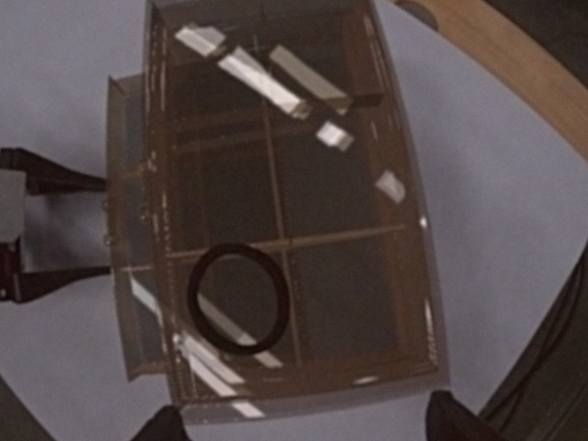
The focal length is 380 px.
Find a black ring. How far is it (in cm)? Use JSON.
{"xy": [284, 307], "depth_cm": 15.1}
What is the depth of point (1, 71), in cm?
30.3
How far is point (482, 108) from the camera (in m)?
0.283
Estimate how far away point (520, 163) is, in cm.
27.5
